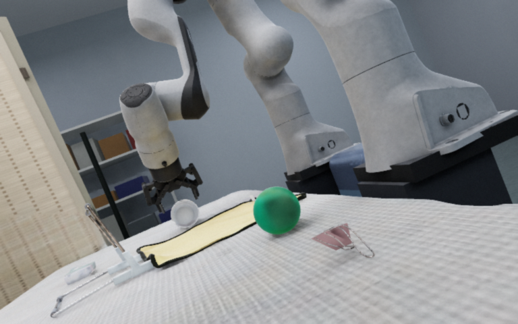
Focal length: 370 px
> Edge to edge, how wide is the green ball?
That'd be about 6.1 centimetres.
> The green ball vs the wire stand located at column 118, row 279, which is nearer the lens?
the green ball
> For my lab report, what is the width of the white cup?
That'd be about 7.3 centimetres.
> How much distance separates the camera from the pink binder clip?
The depth is 30.4 centimetres.
